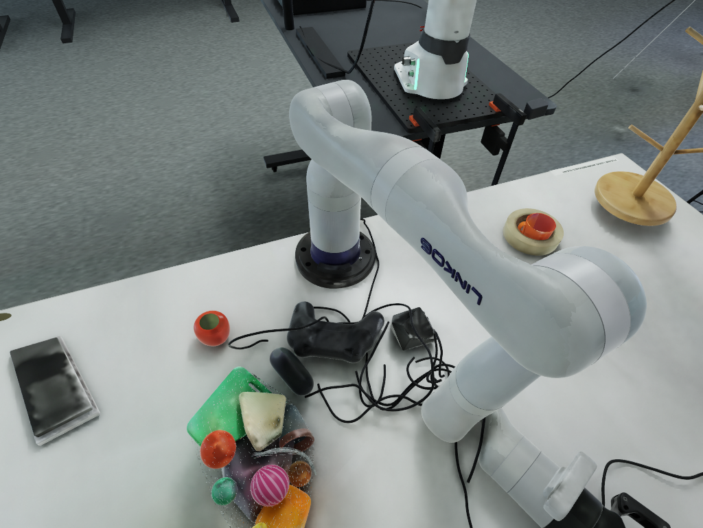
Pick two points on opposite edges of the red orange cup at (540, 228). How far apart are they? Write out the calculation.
Real span ≈ 5.7 cm
Edges: (526, 219), (550, 235)
Apparent span = √((550 - 526)² + (235 - 219)²) = 29 px
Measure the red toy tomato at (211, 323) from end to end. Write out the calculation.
Real span ≈ 5.9 cm
Edges: (211, 310), (211, 346)
Apparent span = 346 - 310 = 36 px
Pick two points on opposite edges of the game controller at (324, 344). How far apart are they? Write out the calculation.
Real span ≈ 14.1 cm
Edges: (293, 350), (378, 334)
Apparent span = √((378 - 293)² + (350 - 334)²) = 86 px
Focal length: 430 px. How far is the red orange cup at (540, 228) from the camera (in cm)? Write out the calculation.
Distance = focal length × real span / apparent span = 430 × 5.7 / 29 = 84.5 cm
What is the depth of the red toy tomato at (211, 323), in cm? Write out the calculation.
Distance = focal length × real span / apparent span = 430 × 5.9 / 36 = 70.5 cm
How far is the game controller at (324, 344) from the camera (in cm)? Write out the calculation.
Distance = focal length × real span / apparent span = 430 × 14.1 / 86 = 70.5 cm
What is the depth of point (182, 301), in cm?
78.0
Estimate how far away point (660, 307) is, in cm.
78.6
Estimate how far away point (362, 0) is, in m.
1.556
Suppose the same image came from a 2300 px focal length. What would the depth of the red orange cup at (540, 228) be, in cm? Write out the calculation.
Distance = focal length × real span / apparent span = 2300 × 5.7 / 29 = 452.1 cm
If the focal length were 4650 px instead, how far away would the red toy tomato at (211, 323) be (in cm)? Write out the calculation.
Distance = focal length × real span / apparent span = 4650 × 5.9 / 36 = 762.1 cm
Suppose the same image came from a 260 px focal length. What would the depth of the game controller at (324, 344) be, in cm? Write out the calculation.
Distance = focal length × real span / apparent span = 260 × 14.1 / 86 = 42.6 cm
